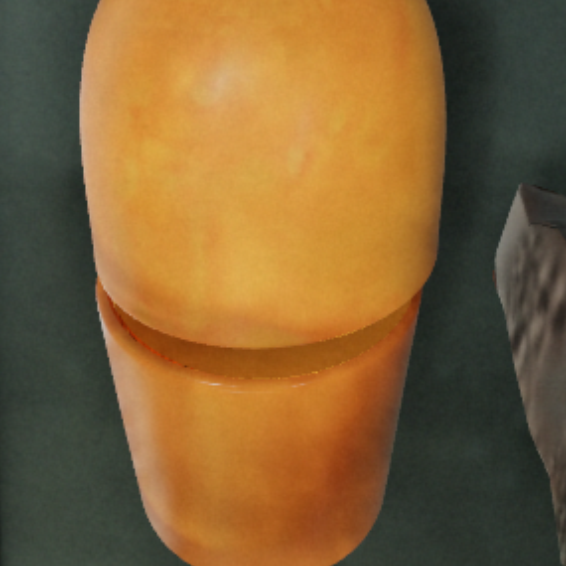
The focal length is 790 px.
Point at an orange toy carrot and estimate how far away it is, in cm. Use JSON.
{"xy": [223, 58], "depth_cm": 6.5}
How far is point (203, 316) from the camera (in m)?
0.08
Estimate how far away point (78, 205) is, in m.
0.12
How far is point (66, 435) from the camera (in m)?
0.14
